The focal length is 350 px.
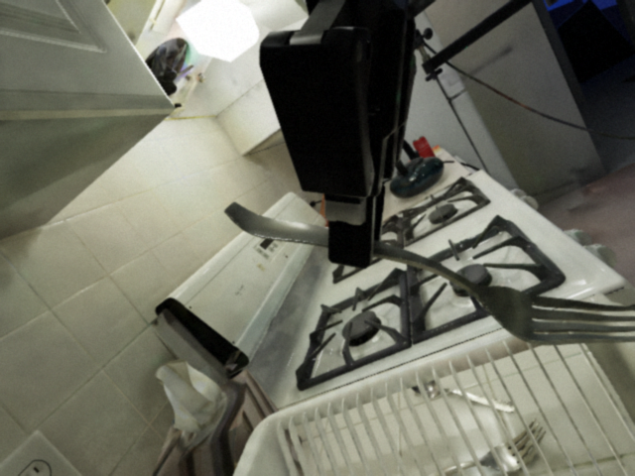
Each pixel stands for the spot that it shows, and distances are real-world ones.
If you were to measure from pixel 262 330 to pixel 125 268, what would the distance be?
10.50 inches

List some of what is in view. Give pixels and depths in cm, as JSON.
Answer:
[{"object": "white dish rack", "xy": [258, 459], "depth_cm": 32.8}, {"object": "stove grate", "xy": [308, 368], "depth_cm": 63.9}, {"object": "crumpled white paper", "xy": [184, 393], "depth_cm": 41.3}]

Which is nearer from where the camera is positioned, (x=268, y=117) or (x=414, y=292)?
(x=414, y=292)

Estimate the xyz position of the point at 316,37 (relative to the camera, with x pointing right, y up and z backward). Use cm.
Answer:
(0.0, 5.3, -9.3)

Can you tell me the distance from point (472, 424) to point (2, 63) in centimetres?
51.0

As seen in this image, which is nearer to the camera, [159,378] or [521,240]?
[159,378]

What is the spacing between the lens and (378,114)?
0.135 m

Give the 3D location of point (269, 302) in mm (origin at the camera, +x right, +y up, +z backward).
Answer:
(-96, -130, -705)

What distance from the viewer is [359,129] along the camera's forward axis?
106 millimetres

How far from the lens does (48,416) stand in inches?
17.04

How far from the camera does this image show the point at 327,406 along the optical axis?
335 mm

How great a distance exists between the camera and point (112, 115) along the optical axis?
0.347 metres

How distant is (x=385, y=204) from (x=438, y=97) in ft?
2.344

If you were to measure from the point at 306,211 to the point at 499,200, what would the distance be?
1.919ft

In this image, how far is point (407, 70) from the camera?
0.150m

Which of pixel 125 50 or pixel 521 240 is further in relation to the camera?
pixel 521 240

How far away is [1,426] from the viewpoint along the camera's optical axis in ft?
1.289

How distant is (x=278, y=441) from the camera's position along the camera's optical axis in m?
0.349
